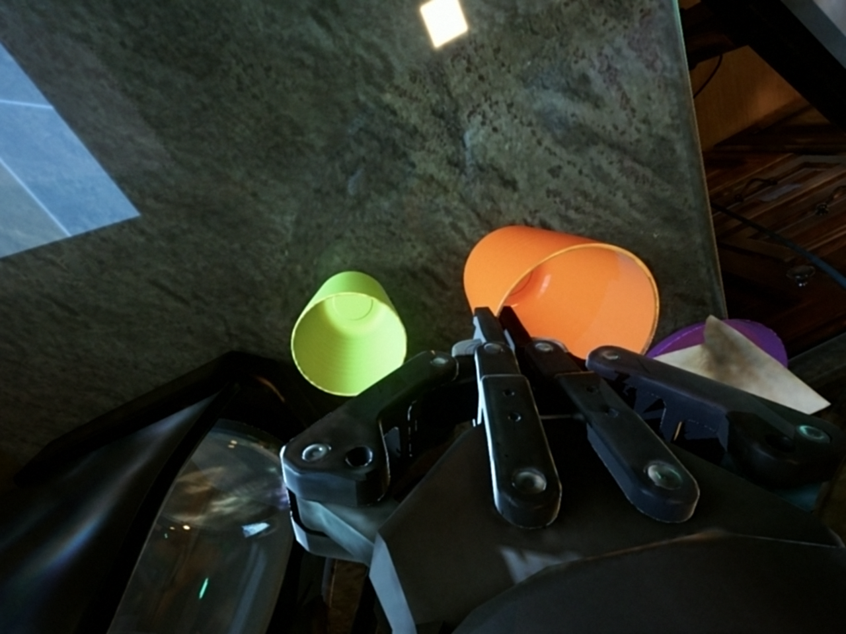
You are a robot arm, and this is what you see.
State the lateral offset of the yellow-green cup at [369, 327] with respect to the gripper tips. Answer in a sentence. With respect to the gripper tips, the lateral displacement of the yellow-green cup at [369, 327] is 2.8 in left.
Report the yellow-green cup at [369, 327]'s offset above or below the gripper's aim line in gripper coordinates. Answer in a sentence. The TCP, moving up or down in gripper coordinates to center on the yellow-green cup at [369, 327], needs to go 2.9 in down.
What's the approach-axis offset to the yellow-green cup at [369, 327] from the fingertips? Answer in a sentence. The fingertips would draw level with the yellow-green cup at [369, 327] after a forward move of 6.3 in.
